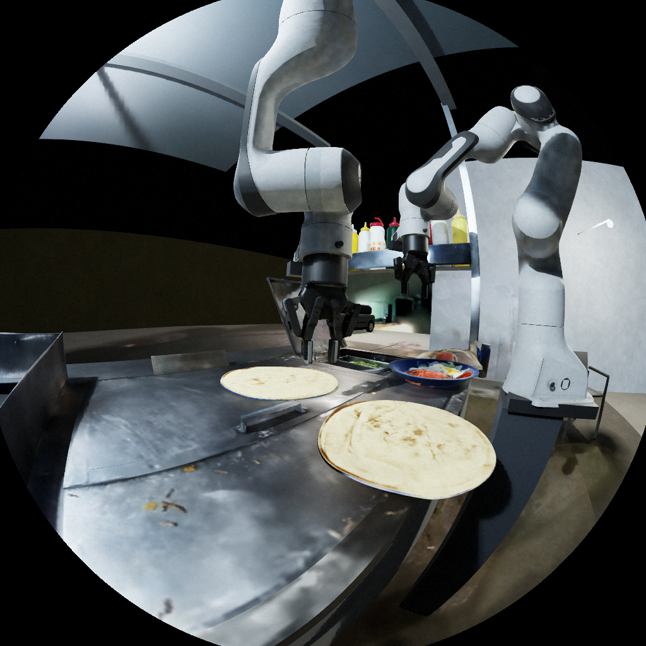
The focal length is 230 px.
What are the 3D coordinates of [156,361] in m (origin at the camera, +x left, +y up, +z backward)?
(0.408, -0.093, -0.465)

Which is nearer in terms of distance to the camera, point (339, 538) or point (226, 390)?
point (339, 538)

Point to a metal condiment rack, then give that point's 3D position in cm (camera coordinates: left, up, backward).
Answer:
[463, 249], at (-48.6, 25.3, -67.6)

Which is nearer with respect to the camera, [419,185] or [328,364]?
[419,185]

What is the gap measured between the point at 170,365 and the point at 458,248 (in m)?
0.945

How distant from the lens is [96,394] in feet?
0.874

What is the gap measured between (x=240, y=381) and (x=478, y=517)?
640 mm

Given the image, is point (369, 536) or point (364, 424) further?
point (364, 424)

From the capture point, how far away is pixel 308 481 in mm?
188

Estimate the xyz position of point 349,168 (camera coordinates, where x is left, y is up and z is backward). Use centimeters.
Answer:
(-3.2, 19.2, -24.4)

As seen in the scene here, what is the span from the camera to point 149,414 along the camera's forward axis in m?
0.262

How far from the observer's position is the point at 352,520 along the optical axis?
0.137m

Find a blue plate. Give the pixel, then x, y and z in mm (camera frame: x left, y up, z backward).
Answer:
(405, 366), at (-230, -121, -617)

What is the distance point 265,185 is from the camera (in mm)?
258

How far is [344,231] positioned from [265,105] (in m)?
0.227

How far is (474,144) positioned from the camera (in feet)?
1.132

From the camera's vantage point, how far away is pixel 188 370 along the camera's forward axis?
0.514 m

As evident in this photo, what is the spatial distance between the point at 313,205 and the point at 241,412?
1.040 ft

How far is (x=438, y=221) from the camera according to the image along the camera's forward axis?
727 mm
